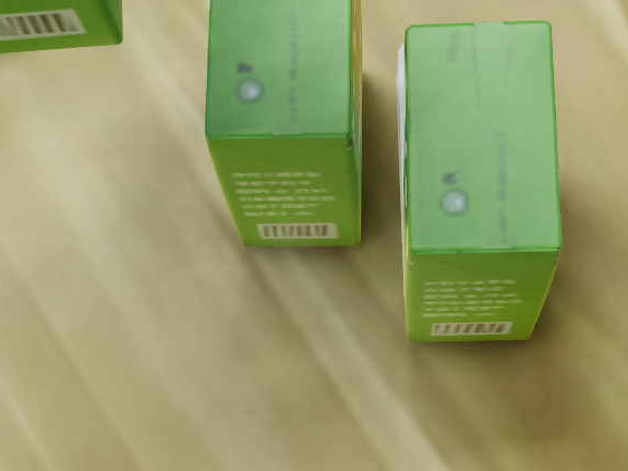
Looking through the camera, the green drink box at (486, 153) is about 40 cm away.
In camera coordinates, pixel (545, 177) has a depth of 39 cm.
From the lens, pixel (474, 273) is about 41 cm away.
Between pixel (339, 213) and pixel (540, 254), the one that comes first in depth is pixel (540, 254).
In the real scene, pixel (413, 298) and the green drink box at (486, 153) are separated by 6 cm, point to point.
